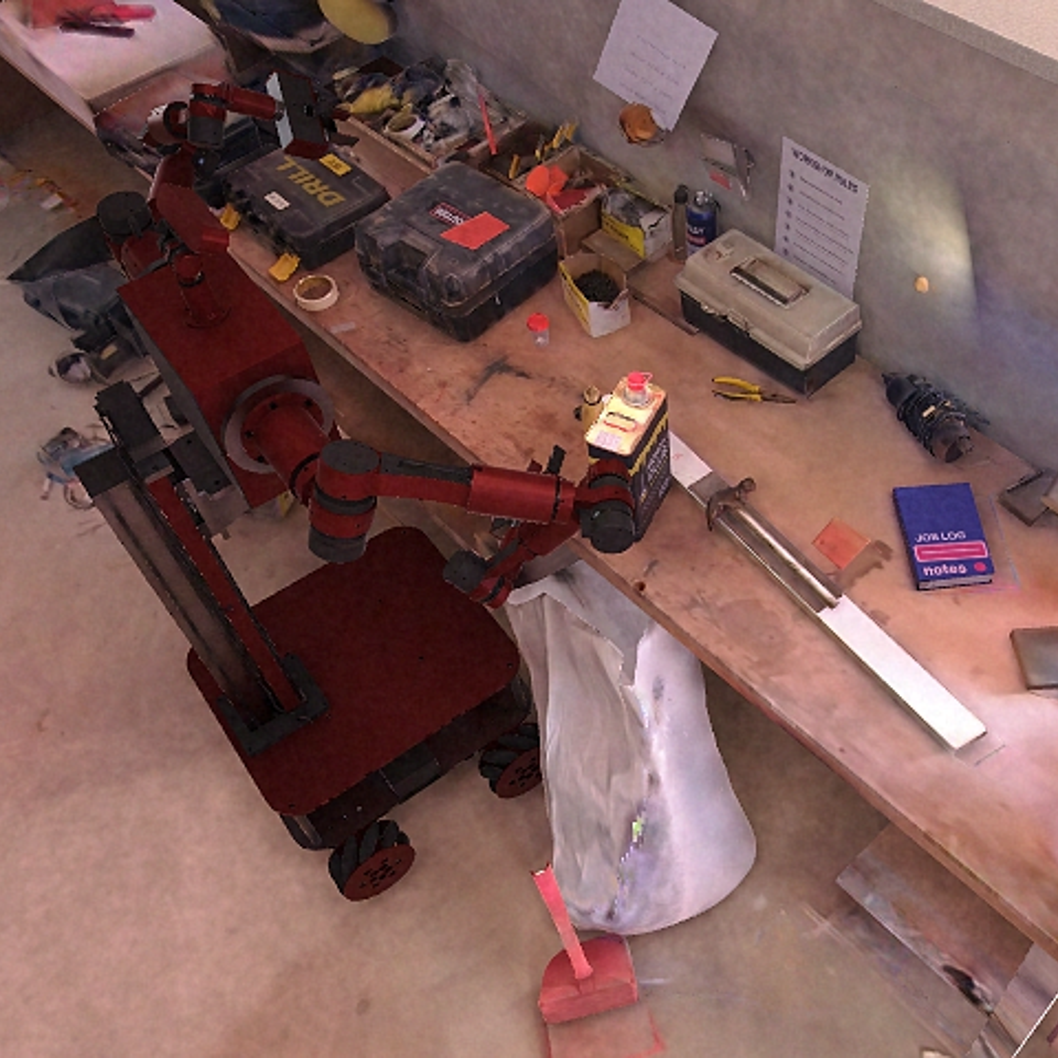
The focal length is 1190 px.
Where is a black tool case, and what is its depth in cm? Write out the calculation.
Location: (417, 256)
Endpoints: (390, 300), (528, 196)
Size in the image = √((528 − 390)² + (300 − 196)²) = 173 px
Real size ≈ 37.4 cm
Depth = focal length × real size / size in the image = 1190 × 37.4 / 173 = 257.3 cm
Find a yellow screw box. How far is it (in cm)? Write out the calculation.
Location: (594, 316)
Endpoints: (583, 251), (610, 332)
Size in the image = √((610 − 583)² + (332 − 251)²) = 85 px
Real size ≈ 19.1 cm
Depth = focal length × real size / size in the image = 1190 × 19.1 / 85 = 267.4 cm
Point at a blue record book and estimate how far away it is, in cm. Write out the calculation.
Location: (933, 536)
Endpoints: (903, 545), (980, 525)
Size in the image = √((980 − 903)² + (545 − 525)²) = 80 px
Real size ≈ 14.8 cm
Depth = focal length × real size / size in the image = 1190 × 14.8 / 80 = 220.2 cm
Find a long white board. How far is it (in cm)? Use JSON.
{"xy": [962, 735], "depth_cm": 190.2}
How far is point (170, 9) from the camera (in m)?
3.181
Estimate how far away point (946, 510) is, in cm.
217.1
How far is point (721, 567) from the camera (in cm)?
214.6
